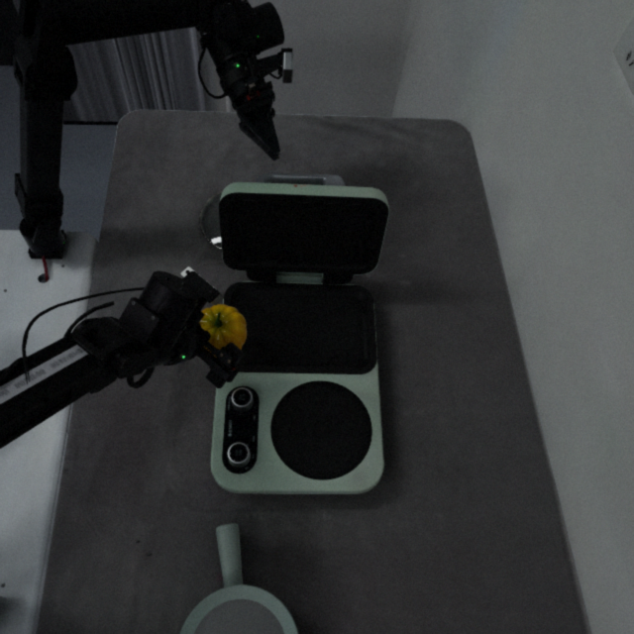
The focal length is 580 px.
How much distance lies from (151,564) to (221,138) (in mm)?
836

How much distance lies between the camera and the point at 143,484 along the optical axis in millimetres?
889

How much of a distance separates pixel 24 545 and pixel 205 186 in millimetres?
706

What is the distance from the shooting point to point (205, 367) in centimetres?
98.7

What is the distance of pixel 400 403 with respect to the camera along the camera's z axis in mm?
981

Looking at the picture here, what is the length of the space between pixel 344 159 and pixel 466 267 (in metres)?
0.348

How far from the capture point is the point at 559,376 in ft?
3.022

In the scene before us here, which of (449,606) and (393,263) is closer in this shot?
(449,606)

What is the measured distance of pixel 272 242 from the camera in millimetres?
942

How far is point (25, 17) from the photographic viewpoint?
743 millimetres

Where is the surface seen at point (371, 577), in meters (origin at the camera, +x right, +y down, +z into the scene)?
(0.081, 0.381, 0.851)

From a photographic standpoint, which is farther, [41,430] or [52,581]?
[41,430]

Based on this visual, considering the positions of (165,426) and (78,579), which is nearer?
(78,579)

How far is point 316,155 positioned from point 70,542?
0.852 meters

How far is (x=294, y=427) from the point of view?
2.941ft

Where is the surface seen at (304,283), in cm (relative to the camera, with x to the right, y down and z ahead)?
(-2.2, -5.8, 101.2)

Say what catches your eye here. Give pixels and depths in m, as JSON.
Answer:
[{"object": "green breakfast machine", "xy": [286, 417], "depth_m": 0.903}]

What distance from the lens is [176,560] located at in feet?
2.766
